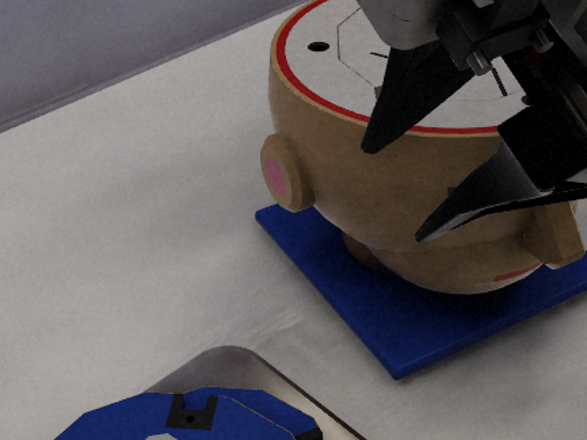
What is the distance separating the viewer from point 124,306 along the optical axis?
21.02 inches

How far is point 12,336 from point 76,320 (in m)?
0.04

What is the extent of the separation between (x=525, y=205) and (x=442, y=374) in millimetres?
169

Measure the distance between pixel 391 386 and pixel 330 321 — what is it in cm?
6.0

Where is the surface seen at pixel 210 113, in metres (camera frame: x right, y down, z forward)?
(-0.067, -0.087, 0.711)

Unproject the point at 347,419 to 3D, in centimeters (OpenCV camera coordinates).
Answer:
(2.9, 10.5, 45.9)

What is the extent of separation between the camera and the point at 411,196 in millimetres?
416

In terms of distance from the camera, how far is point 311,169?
17.49 inches

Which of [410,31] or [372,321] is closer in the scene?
[410,31]

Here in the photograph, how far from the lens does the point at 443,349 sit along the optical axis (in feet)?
1.58

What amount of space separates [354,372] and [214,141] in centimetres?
26.0

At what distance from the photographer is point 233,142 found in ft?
2.21

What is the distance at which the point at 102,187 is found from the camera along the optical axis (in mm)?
634

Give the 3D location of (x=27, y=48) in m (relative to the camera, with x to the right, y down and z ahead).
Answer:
(-0.218, -0.142, 0.717)

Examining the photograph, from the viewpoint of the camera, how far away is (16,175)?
2.137 ft

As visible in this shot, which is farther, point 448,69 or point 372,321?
point 372,321

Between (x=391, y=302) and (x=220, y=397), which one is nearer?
(x=220, y=397)

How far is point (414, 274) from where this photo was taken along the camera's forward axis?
47.1 centimetres

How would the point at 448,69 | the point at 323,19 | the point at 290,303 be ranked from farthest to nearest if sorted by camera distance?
the point at 290,303 → the point at 323,19 → the point at 448,69

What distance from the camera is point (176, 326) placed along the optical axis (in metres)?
0.52

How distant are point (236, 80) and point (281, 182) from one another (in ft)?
1.01

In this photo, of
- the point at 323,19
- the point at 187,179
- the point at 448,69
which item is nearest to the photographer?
the point at 448,69
